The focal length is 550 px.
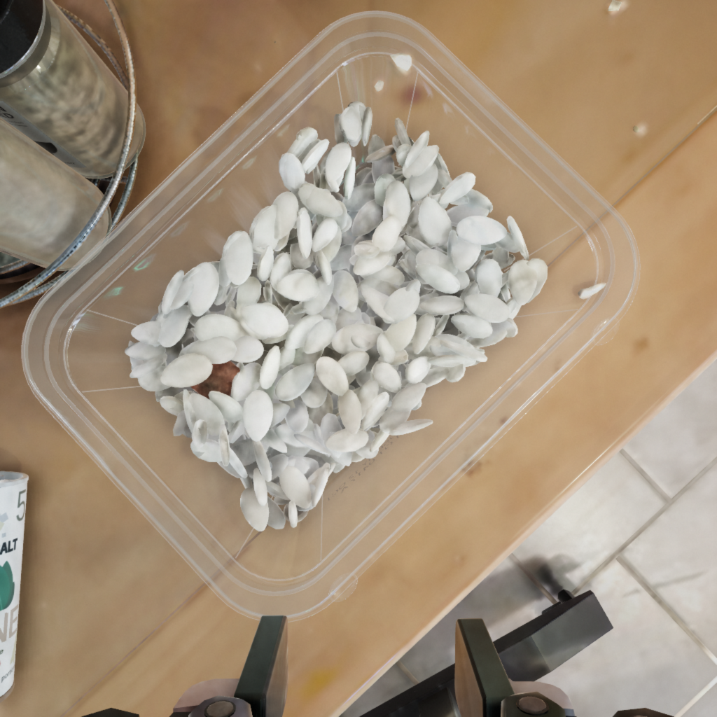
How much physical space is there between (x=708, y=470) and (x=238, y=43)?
119.8cm

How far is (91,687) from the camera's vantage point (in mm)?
247

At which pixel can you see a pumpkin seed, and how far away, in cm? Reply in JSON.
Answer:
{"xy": [255, 409], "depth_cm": 21.5}

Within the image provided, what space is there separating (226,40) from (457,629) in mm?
271

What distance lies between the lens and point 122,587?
250 mm

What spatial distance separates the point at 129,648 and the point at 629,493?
42.72 inches

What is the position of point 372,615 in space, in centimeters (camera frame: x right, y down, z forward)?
(0.6, 11.5, 24.6)

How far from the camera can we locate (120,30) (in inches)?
8.46

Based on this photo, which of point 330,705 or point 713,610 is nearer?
point 330,705

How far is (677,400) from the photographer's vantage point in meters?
1.11

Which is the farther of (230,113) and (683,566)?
(683,566)

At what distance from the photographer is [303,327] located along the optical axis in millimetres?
223

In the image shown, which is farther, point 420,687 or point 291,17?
point 420,687

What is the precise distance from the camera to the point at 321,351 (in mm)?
231

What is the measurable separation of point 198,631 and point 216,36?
280mm

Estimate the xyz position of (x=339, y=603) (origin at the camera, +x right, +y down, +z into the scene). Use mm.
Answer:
(-9, 111, 247)

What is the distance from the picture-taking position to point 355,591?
0.25 meters

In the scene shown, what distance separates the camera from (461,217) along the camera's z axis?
22.5 centimetres
